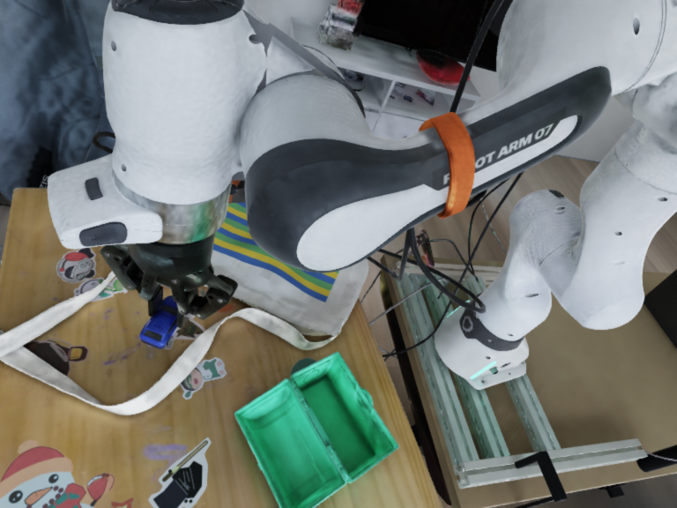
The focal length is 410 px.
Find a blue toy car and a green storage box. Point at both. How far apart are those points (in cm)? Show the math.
Blue toy car: pixel (167, 321), depth ≈ 46.9 cm
Green storage box: pixel (305, 452), depth ≈ 50.8 cm
Difference across the image ≈ 22.7 cm
Depth difference = 50.8 - 46.9 = 3.9 cm
Total distance = √(difference across the image² + depth difference²) = √(22.7² + 3.9²) = 23.0 cm
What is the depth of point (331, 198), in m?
0.228
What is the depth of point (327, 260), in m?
0.258
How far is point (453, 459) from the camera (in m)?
0.790
